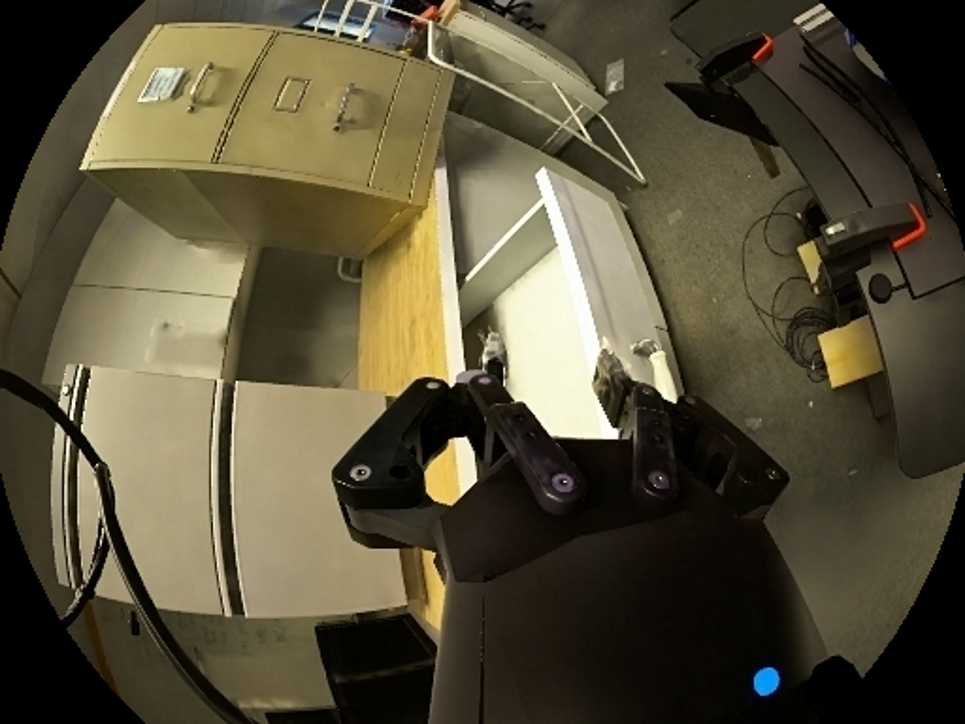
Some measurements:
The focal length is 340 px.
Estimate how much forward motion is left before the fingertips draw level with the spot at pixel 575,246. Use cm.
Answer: 19.1 centimetres.
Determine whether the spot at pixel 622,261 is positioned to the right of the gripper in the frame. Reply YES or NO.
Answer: YES
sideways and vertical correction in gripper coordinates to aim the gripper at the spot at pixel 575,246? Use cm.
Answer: You'd move 5.7 centimetres to the right and 3.9 centimetres up.
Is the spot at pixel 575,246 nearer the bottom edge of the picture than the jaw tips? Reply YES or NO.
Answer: NO.
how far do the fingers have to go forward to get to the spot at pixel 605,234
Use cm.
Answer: About 25.7 centimetres along the axis.
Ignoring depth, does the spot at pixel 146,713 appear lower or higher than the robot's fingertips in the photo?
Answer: The spot at pixel 146,713 is lower in the photo.
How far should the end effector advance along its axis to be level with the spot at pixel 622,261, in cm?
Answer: 24.1 centimetres from the fingertips.
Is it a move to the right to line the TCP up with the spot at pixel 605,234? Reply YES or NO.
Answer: YES
